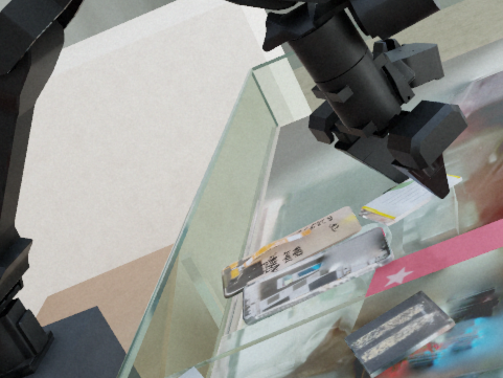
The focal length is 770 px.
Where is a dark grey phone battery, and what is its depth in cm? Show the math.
Pixel: (416, 323)
Opposite edges: (357, 358), (438, 306)
Size in pixels = sqrt((438 - 357)^2 + (358 - 306)^2) = 96 px
True size: about 7.5 cm
Depth = focal length * true size / size in pixels = 770 * 7.5 / 96 = 60.2 cm
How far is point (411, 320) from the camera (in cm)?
60.1
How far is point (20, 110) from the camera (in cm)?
69.6
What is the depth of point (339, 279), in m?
0.700
